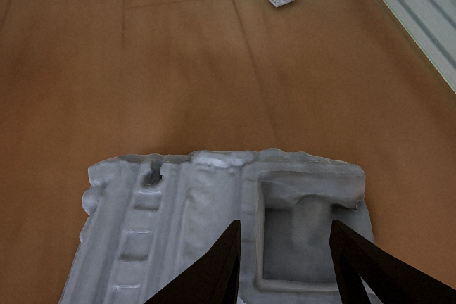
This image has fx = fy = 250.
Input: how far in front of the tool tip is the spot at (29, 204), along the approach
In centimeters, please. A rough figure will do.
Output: 9 cm.
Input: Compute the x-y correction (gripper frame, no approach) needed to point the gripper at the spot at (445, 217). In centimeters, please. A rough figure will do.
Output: 15 cm right, 6 cm down.
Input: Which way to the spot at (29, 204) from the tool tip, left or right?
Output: Left.
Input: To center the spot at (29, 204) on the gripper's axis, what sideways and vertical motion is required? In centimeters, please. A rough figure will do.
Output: 21 cm left, 5 cm down.
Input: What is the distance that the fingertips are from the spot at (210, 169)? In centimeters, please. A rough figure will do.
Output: 6 cm.
